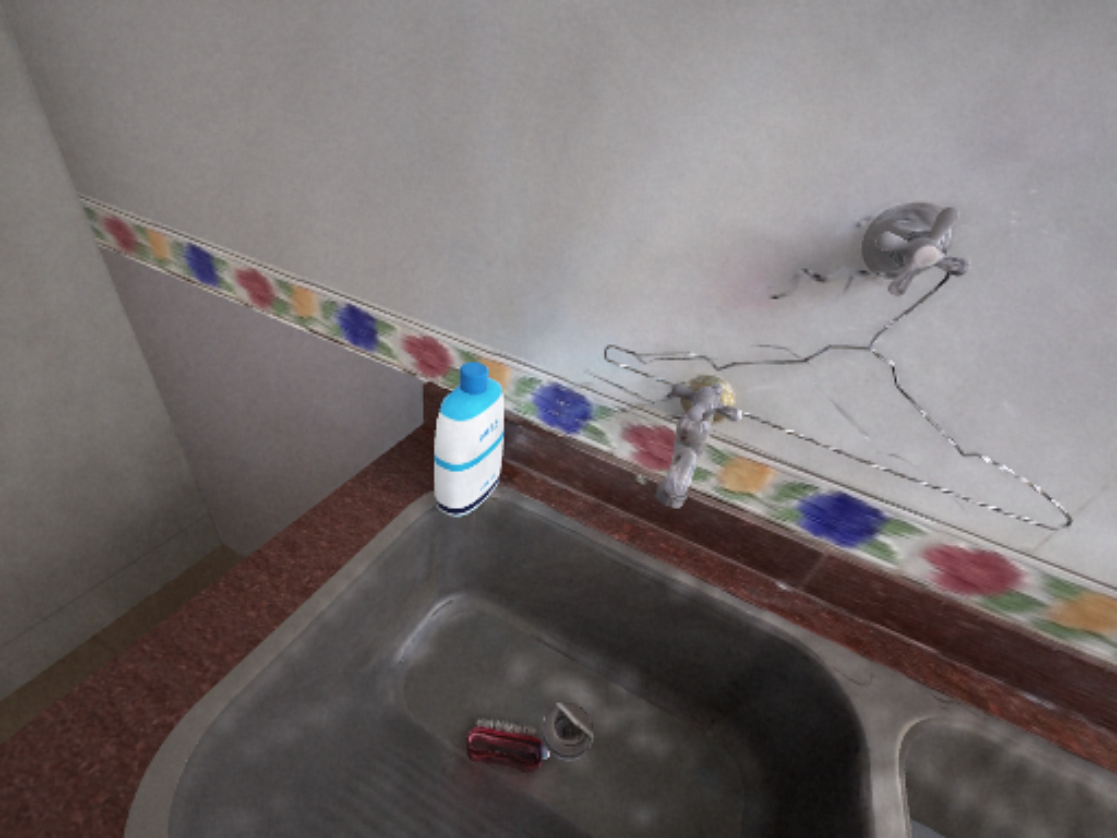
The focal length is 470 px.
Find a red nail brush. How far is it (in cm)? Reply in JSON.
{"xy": [500, 738], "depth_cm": 58.7}
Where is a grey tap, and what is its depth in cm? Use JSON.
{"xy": [683, 450], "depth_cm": 42.6}
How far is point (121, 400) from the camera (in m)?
1.065
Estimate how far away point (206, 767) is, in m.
0.378
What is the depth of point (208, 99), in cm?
63.5
